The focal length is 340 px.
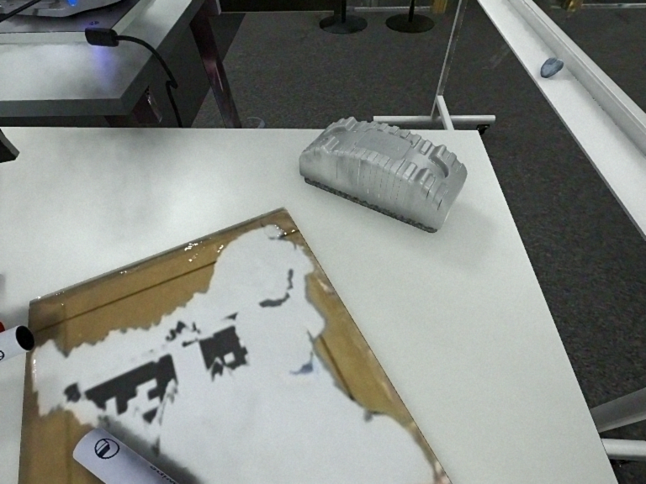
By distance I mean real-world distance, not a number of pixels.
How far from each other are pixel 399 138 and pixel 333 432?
22.5 cm

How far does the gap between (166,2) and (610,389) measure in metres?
1.360

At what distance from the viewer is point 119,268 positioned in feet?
0.881

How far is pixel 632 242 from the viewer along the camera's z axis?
118.1 cm

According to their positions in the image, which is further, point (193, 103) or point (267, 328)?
point (193, 103)

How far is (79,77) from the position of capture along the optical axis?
440 millimetres

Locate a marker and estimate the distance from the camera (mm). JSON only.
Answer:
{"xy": [23, 344], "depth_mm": 212}

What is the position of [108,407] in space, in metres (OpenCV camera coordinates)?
(-0.131, 0.101, 0.205)

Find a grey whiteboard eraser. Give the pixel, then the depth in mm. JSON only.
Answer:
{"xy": [424, 178], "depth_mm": 255}

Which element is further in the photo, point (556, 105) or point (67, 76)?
point (556, 105)

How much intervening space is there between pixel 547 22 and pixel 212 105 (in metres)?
1.567

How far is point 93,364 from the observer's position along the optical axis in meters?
0.222

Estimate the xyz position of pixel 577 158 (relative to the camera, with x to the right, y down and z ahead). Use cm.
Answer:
(111.1, -36.5, 146.9)

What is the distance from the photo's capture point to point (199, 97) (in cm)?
186.6

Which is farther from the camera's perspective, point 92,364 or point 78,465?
point 92,364

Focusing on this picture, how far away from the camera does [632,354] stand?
94.2 centimetres

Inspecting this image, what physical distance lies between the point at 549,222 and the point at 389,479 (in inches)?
53.23

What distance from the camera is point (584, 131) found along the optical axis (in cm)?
48.3

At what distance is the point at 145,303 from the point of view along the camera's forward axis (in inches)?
9.78
